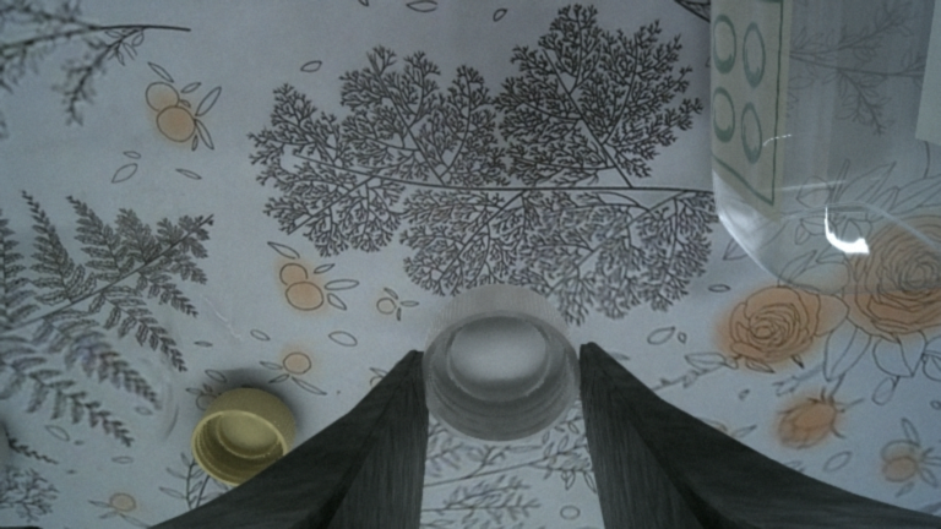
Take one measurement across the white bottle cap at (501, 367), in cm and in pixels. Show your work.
Physical size: about 3.4 cm
Opposite edges: (501, 284), (501, 445)
Apparent size = 445 - 284 = 161 px
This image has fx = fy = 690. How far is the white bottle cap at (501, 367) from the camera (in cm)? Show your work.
Depth = focal length * physical size / apparent size = 690 * 3.4 / 161 = 14.6 cm
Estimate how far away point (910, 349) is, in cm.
21.4
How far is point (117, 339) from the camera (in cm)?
21.7
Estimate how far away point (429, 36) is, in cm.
17.8
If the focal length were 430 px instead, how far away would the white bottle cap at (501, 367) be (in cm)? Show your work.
Depth = focal length * physical size / apparent size = 430 * 3.4 / 161 = 9.1 cm
